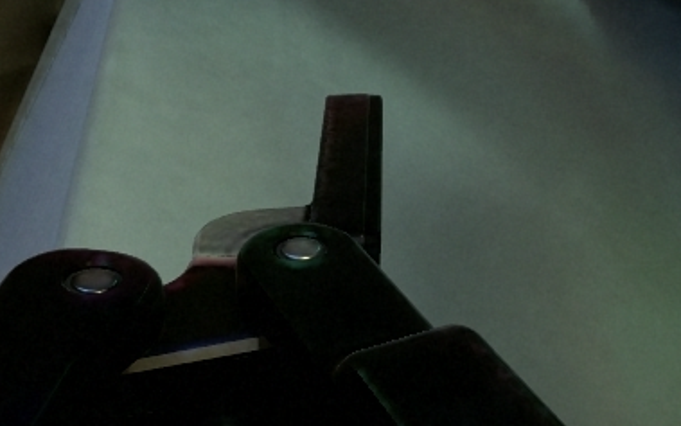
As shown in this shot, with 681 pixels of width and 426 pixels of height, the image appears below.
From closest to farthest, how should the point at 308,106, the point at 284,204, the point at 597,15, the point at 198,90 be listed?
the point at 284,204
the point at 198,90
the point at 308,106
the point at 597,15

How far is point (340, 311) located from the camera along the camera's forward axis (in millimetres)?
115

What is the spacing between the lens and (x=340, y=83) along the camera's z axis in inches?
20.08

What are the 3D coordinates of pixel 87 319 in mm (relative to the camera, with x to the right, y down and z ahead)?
(-21, 9, 113)

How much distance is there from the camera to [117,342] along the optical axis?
0.113 m

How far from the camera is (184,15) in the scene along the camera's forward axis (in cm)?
49.1

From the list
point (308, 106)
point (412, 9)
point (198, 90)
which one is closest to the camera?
point (198, 90)

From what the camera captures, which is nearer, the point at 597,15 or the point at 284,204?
the point at 284,204

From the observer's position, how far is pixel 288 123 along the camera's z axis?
458 millimetres

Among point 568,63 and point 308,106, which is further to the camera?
point 568,63

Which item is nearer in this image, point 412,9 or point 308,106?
point 308,106

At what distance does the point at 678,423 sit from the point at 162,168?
0.583ft

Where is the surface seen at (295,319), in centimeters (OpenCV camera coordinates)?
(-0.4, 0.9, 11.4)

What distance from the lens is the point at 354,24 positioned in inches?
22.55

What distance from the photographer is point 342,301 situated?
116mm

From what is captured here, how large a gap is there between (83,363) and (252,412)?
0.021 metres

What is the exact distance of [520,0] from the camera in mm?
734

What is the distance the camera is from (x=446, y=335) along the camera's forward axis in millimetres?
105

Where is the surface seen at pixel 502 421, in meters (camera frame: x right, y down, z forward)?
(0.011, 0.015, 0.095)

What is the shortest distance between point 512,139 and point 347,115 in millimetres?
401

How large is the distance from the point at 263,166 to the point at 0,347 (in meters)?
0.315

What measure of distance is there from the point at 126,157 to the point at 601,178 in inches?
9.70

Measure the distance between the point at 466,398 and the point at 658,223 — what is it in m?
0.471
